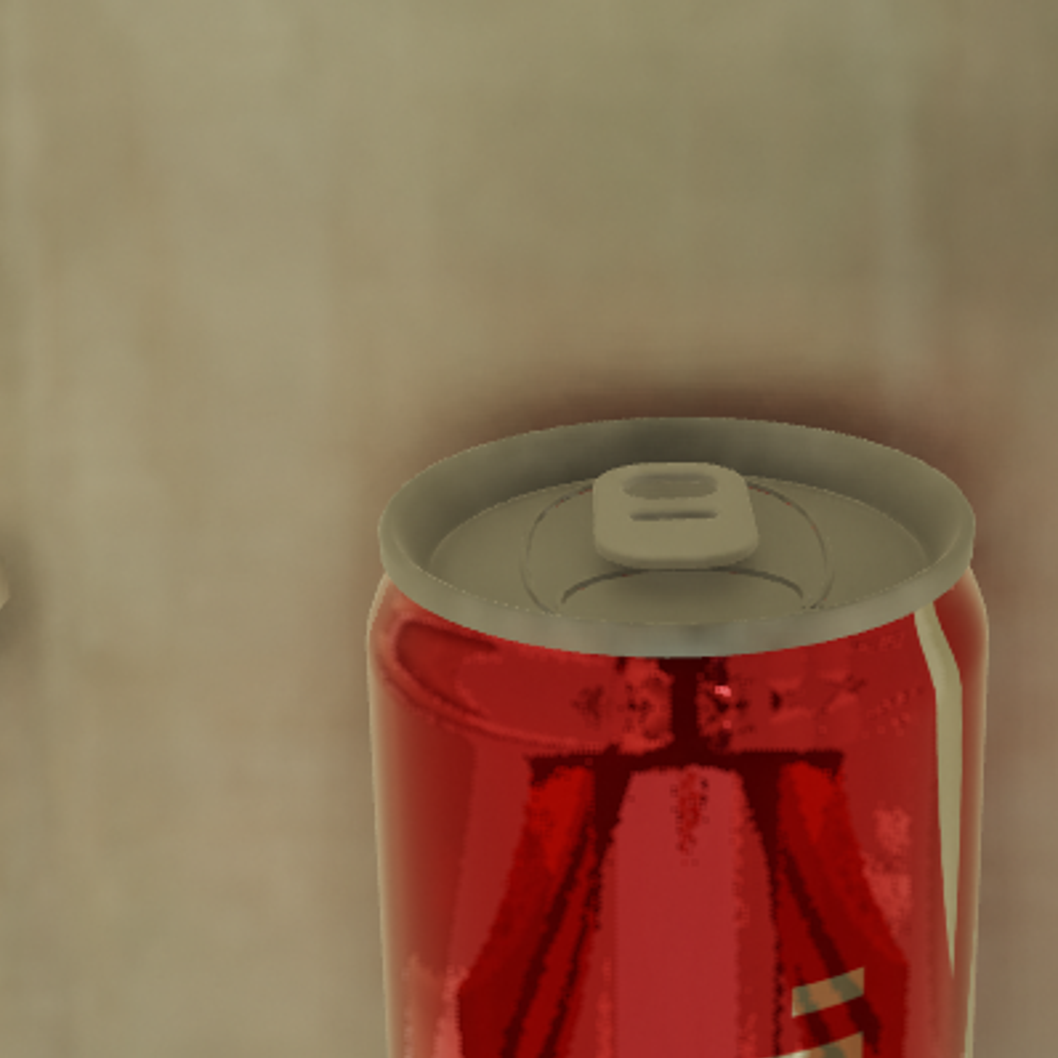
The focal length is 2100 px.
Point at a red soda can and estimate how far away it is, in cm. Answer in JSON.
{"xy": [591, 945], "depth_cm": 16.9}
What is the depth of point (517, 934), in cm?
17.2
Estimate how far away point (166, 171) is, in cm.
22.1
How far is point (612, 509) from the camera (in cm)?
19.2
